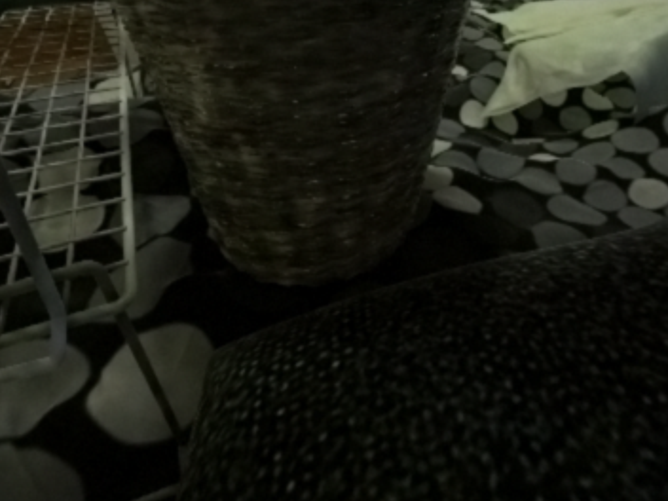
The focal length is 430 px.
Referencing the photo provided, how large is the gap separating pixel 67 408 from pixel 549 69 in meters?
0.59

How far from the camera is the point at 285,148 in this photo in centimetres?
27.5

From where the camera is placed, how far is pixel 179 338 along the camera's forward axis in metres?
0.38

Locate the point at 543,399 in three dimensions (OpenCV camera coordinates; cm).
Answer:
(9.8, 6.1, 22.7)

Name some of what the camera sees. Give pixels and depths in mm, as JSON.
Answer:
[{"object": "wicker basket", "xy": [219, 14], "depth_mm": 203}]

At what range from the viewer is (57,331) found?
0.650ft

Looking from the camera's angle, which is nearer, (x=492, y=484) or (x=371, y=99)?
(x=492, y=484)

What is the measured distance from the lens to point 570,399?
8.87 inches

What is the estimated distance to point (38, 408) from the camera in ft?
1.16

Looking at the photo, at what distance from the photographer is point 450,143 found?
0.53 metres

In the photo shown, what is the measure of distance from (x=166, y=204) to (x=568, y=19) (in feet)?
2.07

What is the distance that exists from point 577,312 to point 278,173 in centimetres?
20.2

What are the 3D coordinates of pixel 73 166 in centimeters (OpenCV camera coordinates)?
(-32.6, -11.9, 52.3)

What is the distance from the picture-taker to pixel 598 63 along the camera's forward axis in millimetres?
475

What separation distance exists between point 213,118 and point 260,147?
0.116 ft

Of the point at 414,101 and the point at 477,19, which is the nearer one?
the point at 414,101

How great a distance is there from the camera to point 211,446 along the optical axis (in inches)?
9.85

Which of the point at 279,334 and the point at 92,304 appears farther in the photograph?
the point at 92,304
